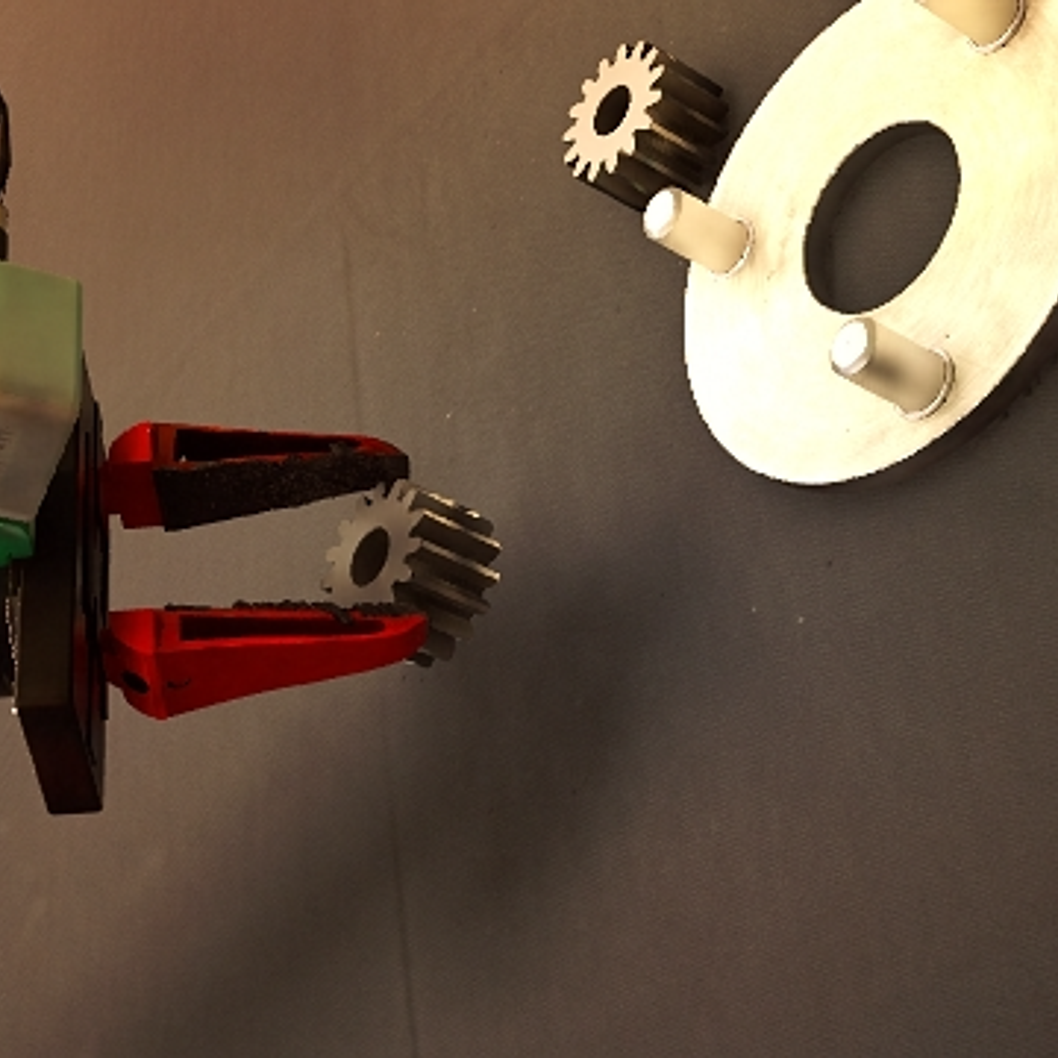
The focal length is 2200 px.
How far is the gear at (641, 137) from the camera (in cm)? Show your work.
Real span ≈ 4.2 cm
Edges: (610, 196), (683, 61)
Span in the image = √((683 − 610)² + (196 − 61)²) = 153 px
Distance from the camera = focal length × real span ÷ span in the image = 2200 × 4.2 ÷ 153 = 60.4 cm
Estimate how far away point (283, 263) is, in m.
0.793
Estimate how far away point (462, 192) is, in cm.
71.0
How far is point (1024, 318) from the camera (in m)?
0.485
